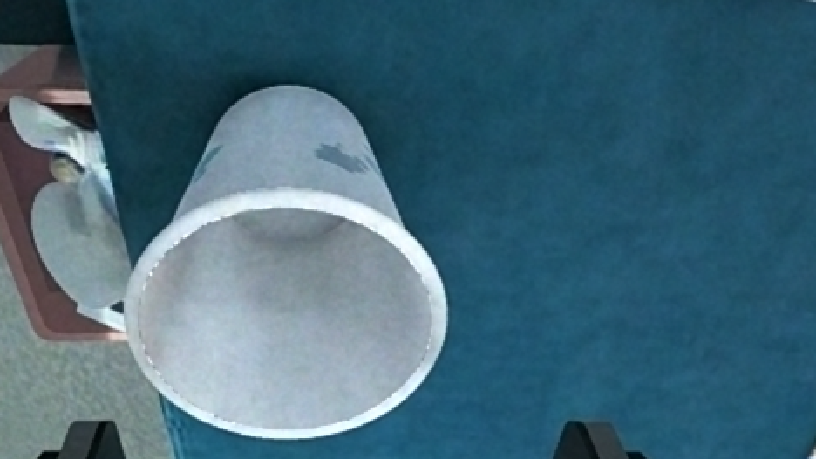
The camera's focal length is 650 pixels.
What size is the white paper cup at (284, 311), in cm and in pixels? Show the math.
Actual size ≈ 8.0 cm
Edges: (202, 155), (346, 429)
Apparent size = √((346 - 202)² + (429 - 155)²) = 310 px
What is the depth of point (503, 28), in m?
0.190
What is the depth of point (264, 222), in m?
0.222
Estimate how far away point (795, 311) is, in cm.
26.1
